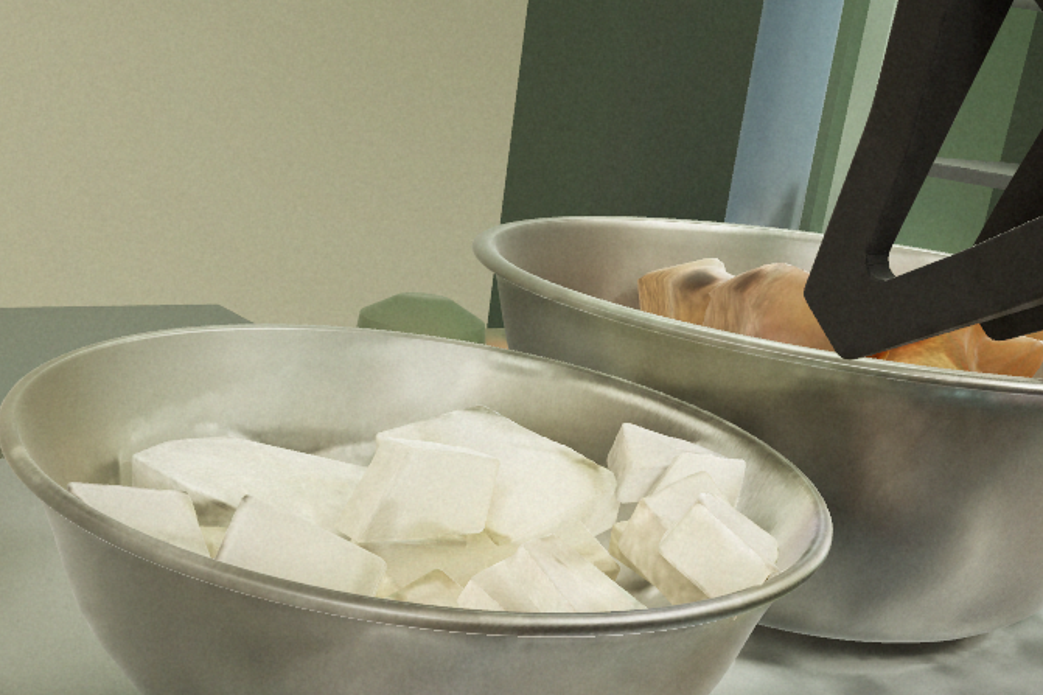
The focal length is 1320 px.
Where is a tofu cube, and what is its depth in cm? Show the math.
Location: (448, 501)
Endpoints: (357, 485), (489, 507)
Apparent size = sqrt((489 - 357)^2 + (507 - 485)^2) = 134 px
Actual size: about 3.0 cm
Depth = focal length * actual size / apparent size = 1320 * 3.0 / 134 = 29.6 cm
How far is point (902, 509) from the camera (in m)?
0.334
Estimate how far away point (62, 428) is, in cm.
29.3
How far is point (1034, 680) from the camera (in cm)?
38.5
